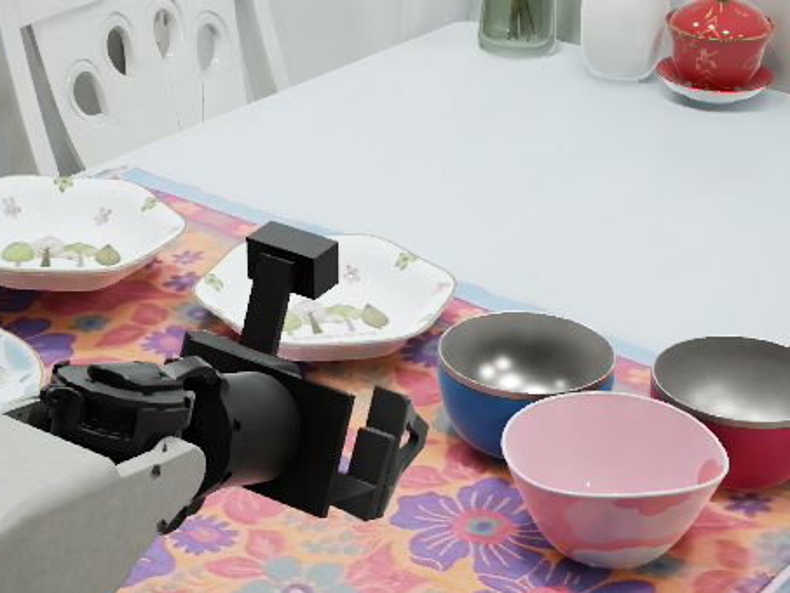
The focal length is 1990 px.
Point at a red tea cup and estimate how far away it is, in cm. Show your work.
Location: (722, 60)
Endpoints: (671, 47), (761, 55)
Apparent size = sqrt((761 - 671)**2 + (55 - 47)**2) = 90 px
True size ~ 8.9 cm
Distance from the camera = focal length * true size / apparent size = 1990 * 8.9 / 90 = 196.8 cm
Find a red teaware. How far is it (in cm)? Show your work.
Location: (740, 23)
Endpoints: (670, 20), (767, 20)
Apparent size = 767 - 670 = 97 px
True size ~ 9.5 cm
Distance from the camera = focal length * true size / apparent size = 1990 * 9.5 / 97 = 194.9 cm
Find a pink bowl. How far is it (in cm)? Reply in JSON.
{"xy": [626, 447], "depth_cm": 131.3}
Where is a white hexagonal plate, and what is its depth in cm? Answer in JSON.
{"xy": [20, 222], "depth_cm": 161.2}
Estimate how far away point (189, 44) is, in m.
2.037
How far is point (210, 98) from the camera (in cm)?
205.9
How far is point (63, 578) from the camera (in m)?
0.845
